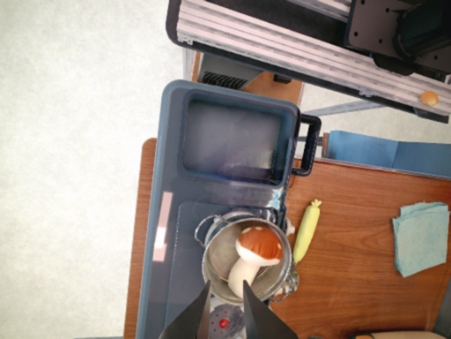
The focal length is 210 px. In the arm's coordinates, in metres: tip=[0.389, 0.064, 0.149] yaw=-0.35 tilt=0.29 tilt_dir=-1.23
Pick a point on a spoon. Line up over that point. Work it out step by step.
Spoon: pixel (304, 236)
Spot straight below the gripper: (216, 249)
Gap right in the picture ≈ 0.140 m
Gap up in the picture ≈ -0.016 m, after correcting for the viewing angle (in raw pixels, the point is above the landing spot)
Picture right, in the arm's axes = (cos(yaw), sin(yaw)) = (cos(-0.35), sin(-0.35)) = (0.939, -0.343)
Picture up, in the arm's axes = (-sin(yaw), cos(yaw)) = (0.343, 0.939)
Move = gap right · picture right + gap up · picture up = 0.140 · (0.939, -0.343) + (-0.016) · (0.343, 0.939) = (0.126, -0.063) m
Target = tip + move = (0.389, 0.064) + (0.126, -0.063) = (0.515, 0.001) m
Length of the move = √(0.126² + (-0.063)²) = 0.141 m
Lined up to begin with (within 0.02 m)? 0.141 ≥ 0.02, so no
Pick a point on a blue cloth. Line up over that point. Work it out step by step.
Blue cloth: pixel (417, 242)
Spot straight below the gripper: (216, 249)
Gap right in the picture ≈ 0.361 m
Gap up in the picture ≈ -0.049 m, after correcting for the viewing angle (in raw pixels, the point is above the landing spot)
Picture right, in the arm's axes = (cos(yaw), sin(yaw)) = (cos(-0.35), sin(-0.35)) = (0.939, -0.343)
Picture up, in the arm's axes = (-sin(yaw), cos(yaw)) = (0.343, 0.939)
Move = gap right · picture right + gap up · picture up = 0.361 · (0.939, -0.343) + (-0.049) · (0.343, 0.939) = (0.322, -0.170) m
Target = tip + move = (0.389, 0.064) + (0.322, -0.170) = (0.711, -0.106) m
Length of the move = √(0.322² + (-0.170)²) = 0.364 m
Lined up to begin with (within 0.02 m)? 0.364 ≥ 0.02, so no
